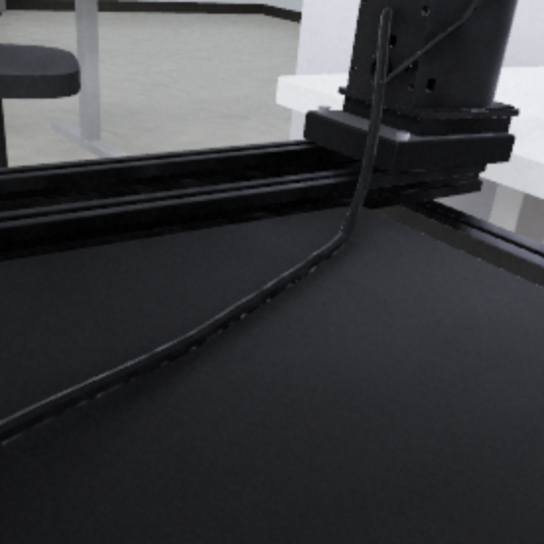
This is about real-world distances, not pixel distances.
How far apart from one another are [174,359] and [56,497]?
8.3 cm

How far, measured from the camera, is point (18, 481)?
0.202 m

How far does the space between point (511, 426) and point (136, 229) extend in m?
0.207

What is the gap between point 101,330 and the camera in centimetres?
28.8

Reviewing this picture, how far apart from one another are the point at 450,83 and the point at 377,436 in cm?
31.0

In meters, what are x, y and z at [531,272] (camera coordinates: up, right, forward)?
(-0.002, 0.136, 0.413)

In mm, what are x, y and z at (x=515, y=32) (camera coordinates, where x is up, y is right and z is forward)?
(312, 324, 1096)

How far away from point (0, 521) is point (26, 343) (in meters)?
0.095

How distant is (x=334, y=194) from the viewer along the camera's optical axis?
1.461ft

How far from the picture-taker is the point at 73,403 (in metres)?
0.219

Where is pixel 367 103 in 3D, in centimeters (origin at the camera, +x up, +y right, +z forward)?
(10.4, 6.0, 51.4)

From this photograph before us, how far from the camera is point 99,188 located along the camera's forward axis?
0.435 meters

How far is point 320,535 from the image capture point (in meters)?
0.193

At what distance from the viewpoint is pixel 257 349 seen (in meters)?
0.284

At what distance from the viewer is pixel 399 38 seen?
0.481 m

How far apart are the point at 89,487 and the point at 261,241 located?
0.206 m

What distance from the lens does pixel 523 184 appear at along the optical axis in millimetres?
614

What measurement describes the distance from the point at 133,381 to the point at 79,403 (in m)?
0.035
